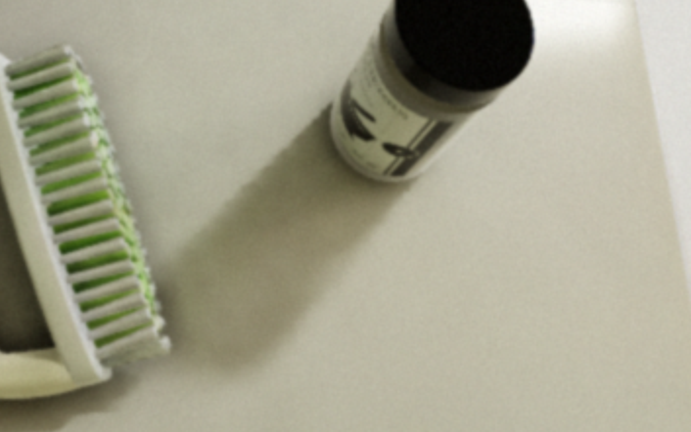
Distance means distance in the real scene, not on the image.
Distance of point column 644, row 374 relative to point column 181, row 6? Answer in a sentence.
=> The segment joining point column 181, row 6 and point column 644, row 374 has a length of 225 millimetres.
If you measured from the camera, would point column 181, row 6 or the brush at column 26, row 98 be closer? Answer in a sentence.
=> Comparing how far point column 181, row 6 and the brush at column 26, row 98 are from the camera, the nearer is the brush at column 26, row 98.
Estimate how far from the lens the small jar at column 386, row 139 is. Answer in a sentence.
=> By my estimate, the small jar at column 386, row 139 is 284 millimetres from the camera.
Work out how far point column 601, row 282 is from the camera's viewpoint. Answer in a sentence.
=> The distance between the camera and point column 601, row 282 comes out to 328 millimetres.
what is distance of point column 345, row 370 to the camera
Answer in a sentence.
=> The distance from the camera to point column 345, row 370 is 296 millimetres.
